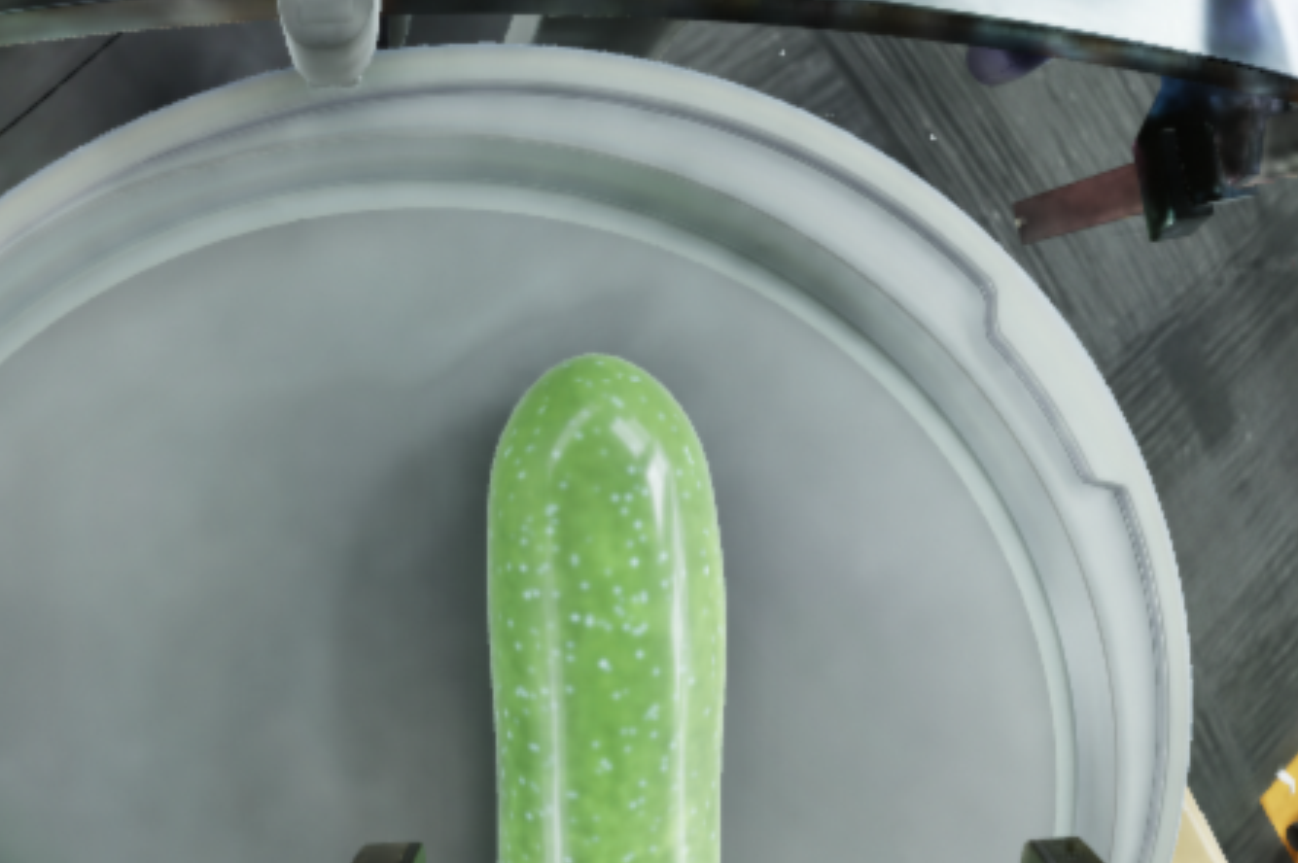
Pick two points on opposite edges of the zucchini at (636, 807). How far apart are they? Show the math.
Real size ≈ 3.8 cm
Edge pixels: (498, 807), (719, 807)
Size in the image = 719 − 498 = 221 px
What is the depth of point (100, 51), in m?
0.84
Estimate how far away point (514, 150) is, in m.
0.19
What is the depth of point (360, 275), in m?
0.19
